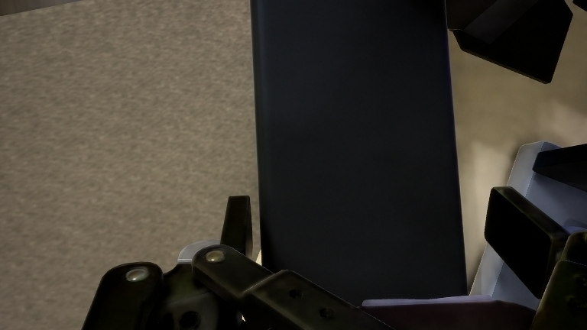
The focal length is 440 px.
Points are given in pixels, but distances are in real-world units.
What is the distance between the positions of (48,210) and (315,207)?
90.4cm

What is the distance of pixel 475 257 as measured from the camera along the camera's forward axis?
209 millimetres

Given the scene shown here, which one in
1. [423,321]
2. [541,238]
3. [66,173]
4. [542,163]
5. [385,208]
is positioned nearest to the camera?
[423,321]

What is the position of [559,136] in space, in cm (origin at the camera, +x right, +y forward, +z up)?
(13.0, 21.6, 1.4)

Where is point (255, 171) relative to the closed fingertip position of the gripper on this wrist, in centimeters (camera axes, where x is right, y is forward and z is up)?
(-10.8, 77.0, -0.1)

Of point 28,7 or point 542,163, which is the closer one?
point 542,163

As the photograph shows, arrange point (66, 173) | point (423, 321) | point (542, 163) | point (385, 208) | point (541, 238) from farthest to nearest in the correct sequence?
point (66, 173)
point (542, 163)
point (385, 208)
point (541, 238)
point (423, 321)

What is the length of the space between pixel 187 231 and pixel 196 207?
2.06 inches

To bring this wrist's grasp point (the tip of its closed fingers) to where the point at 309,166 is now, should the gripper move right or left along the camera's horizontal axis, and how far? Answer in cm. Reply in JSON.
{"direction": "left", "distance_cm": 2.2}

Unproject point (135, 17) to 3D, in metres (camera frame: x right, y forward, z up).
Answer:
(-0.337, 0.946, 0.314)

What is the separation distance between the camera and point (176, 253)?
918 millimetres

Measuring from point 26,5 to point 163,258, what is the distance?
0.605 metres

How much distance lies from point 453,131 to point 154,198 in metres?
0.838

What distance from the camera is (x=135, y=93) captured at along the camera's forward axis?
93.2cm

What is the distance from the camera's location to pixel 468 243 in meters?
0.209

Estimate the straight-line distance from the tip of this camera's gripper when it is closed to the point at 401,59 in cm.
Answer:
5.5

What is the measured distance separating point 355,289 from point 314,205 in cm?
3.3

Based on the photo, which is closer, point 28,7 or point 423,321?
point 423,321

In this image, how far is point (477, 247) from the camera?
0.686 feet

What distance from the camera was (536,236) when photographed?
5.18 inches

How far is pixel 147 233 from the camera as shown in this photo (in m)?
0.916

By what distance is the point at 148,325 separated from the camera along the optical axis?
106 millimetres

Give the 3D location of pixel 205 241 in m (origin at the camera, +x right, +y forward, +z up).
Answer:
(-0.025, 0.129, -0.022)

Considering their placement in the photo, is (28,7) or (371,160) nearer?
(371,160)

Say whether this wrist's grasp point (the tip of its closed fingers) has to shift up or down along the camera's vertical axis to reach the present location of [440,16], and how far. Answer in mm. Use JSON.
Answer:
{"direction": "up", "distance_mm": 69}

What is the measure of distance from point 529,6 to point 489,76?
39 mm

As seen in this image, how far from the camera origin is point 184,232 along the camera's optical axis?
922mm
